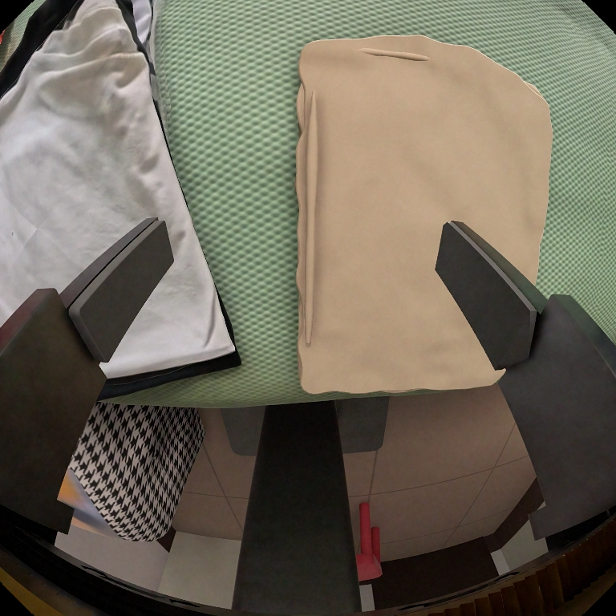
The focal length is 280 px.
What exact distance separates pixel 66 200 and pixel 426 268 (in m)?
0.259

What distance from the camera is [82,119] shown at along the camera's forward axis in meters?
0.106

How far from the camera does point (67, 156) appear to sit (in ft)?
0.385

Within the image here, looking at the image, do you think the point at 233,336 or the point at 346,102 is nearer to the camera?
the point at 346,102

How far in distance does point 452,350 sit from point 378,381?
7.1cm

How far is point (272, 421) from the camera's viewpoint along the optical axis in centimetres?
54.4

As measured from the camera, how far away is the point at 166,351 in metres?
0.207

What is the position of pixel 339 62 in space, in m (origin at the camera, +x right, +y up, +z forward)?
(0.021, 0.166, 0.141)

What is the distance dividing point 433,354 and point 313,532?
0.986 ft

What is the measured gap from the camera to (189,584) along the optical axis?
83.8cm

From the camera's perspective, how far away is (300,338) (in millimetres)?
218

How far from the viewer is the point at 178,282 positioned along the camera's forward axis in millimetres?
183

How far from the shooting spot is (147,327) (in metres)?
0.198

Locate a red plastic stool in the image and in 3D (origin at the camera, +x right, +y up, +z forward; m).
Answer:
(371, 559), at (0.238, -0.938, 0.747)

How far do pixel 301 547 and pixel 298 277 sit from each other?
35.1 cm

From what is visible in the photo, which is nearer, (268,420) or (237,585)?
(237,585)

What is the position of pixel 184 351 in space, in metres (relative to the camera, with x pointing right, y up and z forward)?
(-0.098, -0.035, 0.209)

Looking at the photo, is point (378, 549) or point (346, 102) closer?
point (346, 102)
